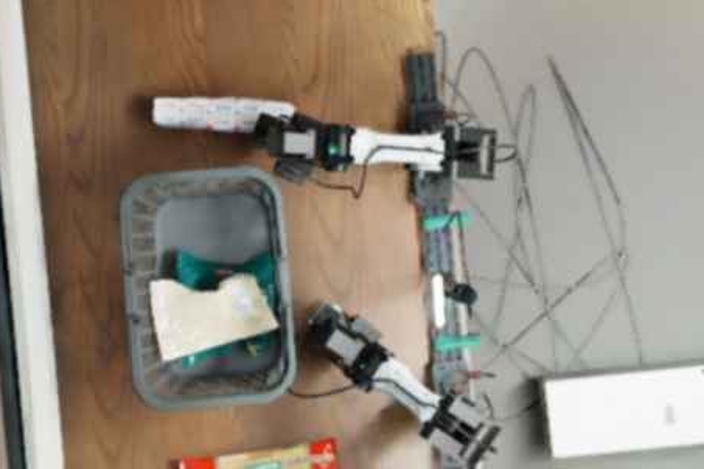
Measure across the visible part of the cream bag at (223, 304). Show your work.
True size: about 21.1 cm
Edges: (153, 322), (262, 295)
Apparent size = sqrt((262 - 153)^2 + (322 - 295)^2) = 112 px
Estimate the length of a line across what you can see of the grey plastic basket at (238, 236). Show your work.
True size: about 43.8 cm
Edges: (197, 169), (216, 408)
Apparent size = sqrt((216 - 197)^2 + (408 - 169)^2) = 240 px
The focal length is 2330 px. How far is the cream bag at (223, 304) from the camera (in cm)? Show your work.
Distance = focal length * true size / apparent size = 2330 * 21.1 / 112 = 439.0 cm
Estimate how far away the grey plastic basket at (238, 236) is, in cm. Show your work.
Distance = focal length * true size / apparent size = 2330 * 43.8 / 240 = 425.2 cm
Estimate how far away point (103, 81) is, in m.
4.57
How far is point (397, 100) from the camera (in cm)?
454.6
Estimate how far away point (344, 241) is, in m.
4.54
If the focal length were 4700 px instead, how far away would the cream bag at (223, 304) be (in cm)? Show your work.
Distance = focal length * true size / apparent size = 4700 * 21.1 / 112 = 885.4 cm
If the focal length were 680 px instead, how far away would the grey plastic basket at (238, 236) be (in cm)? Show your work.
Distance = focal length * true size / apparent size = 680 * 43.8 / 240 = 124.1 cm
